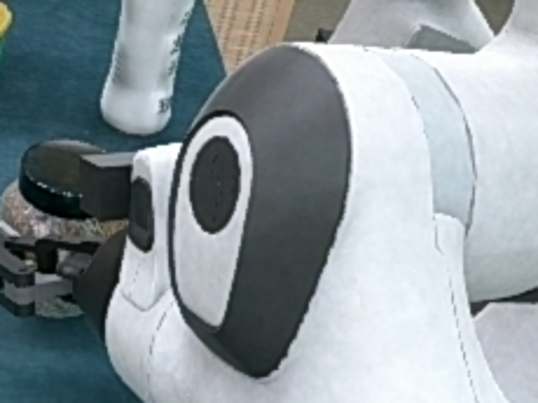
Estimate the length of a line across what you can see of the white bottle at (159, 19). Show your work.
True size: about 5.6 cm
Edge pixels: (122, 11), (186, 25)
Size in the image = sqrt((186 - 122)^2 + (25 - 11)^2) = 66 px
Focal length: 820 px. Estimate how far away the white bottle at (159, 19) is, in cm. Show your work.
Distance from the camera = focal length * true size / size in the image = 820 * 5.6 / 66 = 69.6 cm
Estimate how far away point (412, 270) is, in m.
0.249
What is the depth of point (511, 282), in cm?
29.9
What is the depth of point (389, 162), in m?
0.246
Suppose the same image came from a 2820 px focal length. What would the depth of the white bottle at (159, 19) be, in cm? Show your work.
Distance from the camera = focal length * true size / size in the image = 2820 * 5.6 / 66 = 239.3 cm
